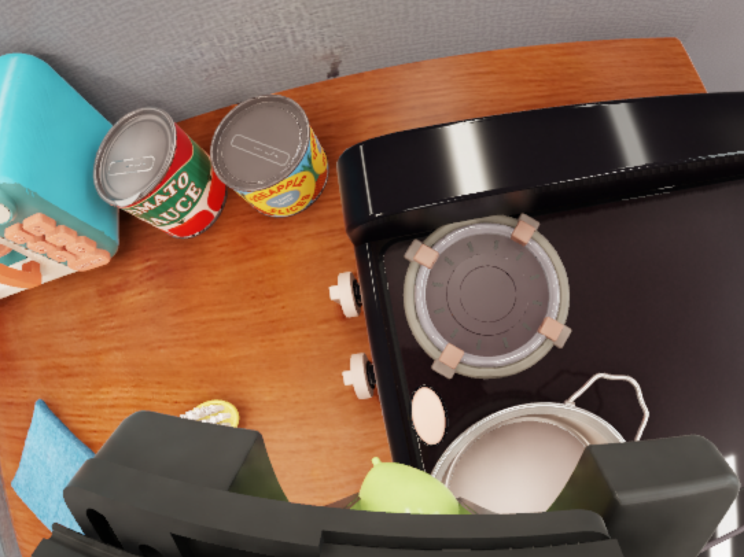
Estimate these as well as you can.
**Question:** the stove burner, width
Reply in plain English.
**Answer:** That'd be about 8.7 cm.

